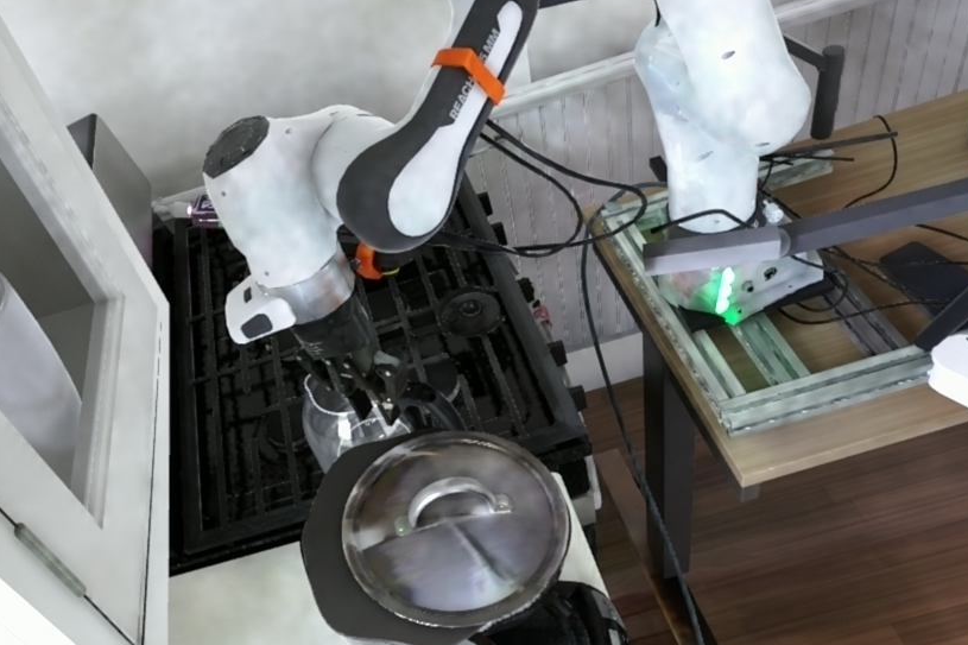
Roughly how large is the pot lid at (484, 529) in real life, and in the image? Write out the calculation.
True size ≈ 19.0 cm
Endpoints: (342, 529), (568, 529)
Size in the image = 568 − 342 = 226 px
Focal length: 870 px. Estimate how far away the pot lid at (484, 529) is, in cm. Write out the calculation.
Depth = focal length × true size ÷ size in the image = 870 × 19.0 ÷ 226 = 73.1 cm
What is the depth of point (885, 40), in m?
1.755
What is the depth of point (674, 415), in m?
1.408
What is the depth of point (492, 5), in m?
0.697
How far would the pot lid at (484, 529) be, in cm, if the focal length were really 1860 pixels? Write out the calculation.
Depth = focal length × true size ÷ size in the image = 1860 × 19.0 ÷ 226 = 156.4 cm
